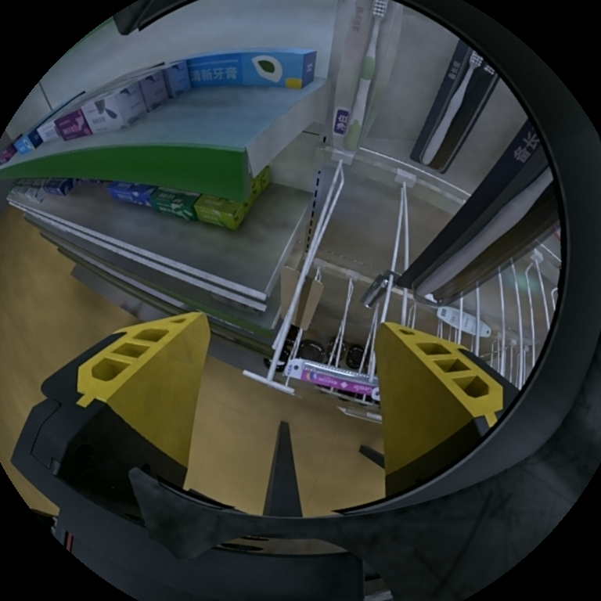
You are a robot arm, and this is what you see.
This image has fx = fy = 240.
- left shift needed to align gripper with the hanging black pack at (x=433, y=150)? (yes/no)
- No
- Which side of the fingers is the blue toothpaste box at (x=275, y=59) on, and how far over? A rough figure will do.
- Left by 2 centimetres
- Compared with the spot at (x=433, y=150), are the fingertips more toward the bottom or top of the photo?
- Bottom
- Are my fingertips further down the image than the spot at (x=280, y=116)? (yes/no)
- Yes
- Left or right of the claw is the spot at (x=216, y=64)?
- Left
